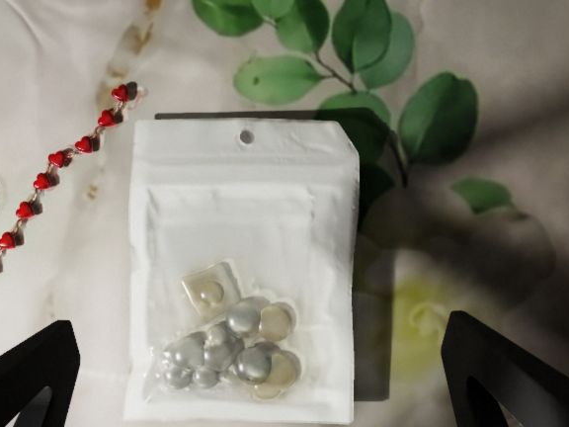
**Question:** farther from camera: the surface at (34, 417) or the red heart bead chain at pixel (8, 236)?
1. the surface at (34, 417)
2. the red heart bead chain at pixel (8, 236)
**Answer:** 2

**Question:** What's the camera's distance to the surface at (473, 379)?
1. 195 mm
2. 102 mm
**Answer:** 2

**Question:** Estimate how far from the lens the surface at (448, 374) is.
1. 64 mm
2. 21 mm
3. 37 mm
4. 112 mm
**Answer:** 4

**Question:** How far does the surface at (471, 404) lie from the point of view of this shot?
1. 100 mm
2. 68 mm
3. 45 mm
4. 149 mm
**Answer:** 1

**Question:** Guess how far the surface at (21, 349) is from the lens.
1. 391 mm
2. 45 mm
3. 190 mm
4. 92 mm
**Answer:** 4

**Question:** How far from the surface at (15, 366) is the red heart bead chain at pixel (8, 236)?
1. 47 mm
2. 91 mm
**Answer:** 2

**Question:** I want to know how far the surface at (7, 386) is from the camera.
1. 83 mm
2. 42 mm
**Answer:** 1

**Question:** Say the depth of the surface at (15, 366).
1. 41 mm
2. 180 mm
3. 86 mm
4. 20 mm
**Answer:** 3

